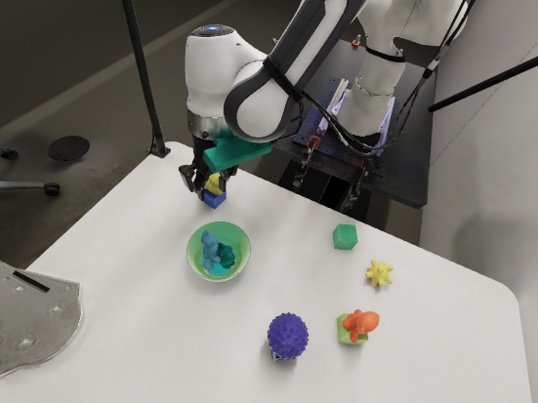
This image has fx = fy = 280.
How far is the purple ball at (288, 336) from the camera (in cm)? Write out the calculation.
True span ≈ 8.1 cm
Edges: (267, 336), (308, 336)
Apparent span = 308 − 267 = 41 px
Depth = focal length × true span / apparent span = 280 × 8.1 / 41 = 55.3 cm
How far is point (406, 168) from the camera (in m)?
0.905
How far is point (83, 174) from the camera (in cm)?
153.0
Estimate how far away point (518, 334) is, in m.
0.744
